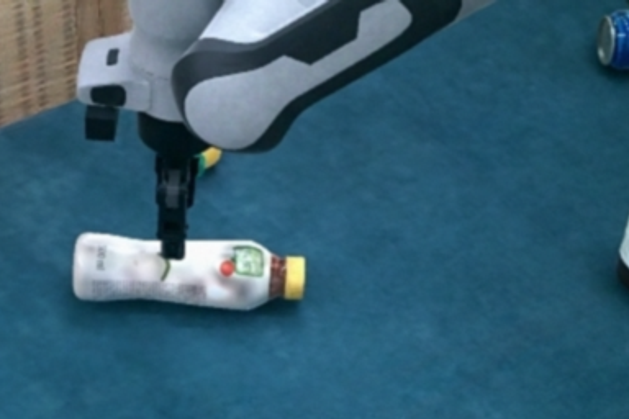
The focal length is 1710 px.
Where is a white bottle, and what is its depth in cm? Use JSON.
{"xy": [135, 277], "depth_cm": 163.9}
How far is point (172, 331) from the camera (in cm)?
165.7
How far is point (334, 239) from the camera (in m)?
1.743
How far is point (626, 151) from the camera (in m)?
1.837
